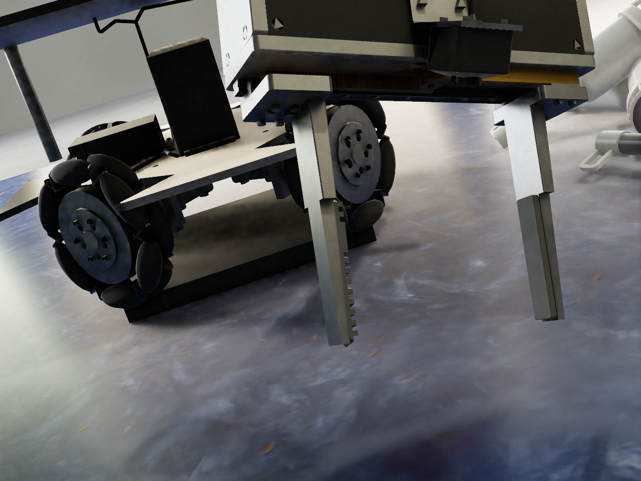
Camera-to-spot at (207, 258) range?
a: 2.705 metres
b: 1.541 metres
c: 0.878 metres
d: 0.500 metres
c
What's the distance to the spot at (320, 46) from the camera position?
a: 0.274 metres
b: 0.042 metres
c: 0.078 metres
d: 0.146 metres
a
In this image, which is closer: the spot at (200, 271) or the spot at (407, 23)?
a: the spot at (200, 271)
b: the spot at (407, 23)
b
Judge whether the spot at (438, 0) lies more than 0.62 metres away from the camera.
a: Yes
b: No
b
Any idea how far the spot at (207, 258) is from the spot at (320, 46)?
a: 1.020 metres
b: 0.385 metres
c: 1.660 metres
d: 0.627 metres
d
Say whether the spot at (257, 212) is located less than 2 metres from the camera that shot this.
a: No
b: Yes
b
